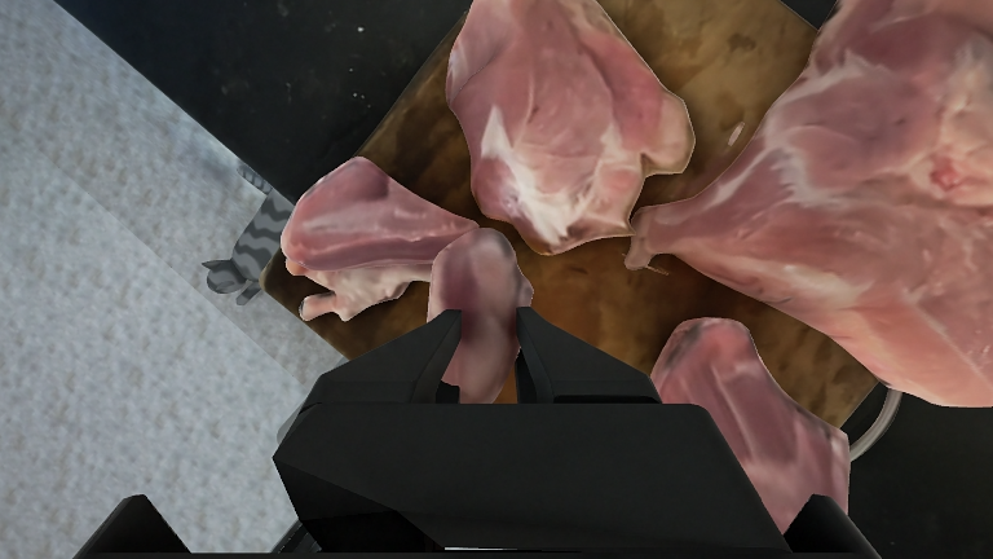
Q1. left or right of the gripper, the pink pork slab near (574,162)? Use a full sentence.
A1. The side of the gripper that the pink pork slab near (574,162) is on is the right.

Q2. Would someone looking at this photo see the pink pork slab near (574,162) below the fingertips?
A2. No.

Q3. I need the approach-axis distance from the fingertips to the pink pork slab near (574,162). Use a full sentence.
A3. Along the tool axis, the pink pork slab near (574,162) sits beyond the tool tip by 6.0cm.

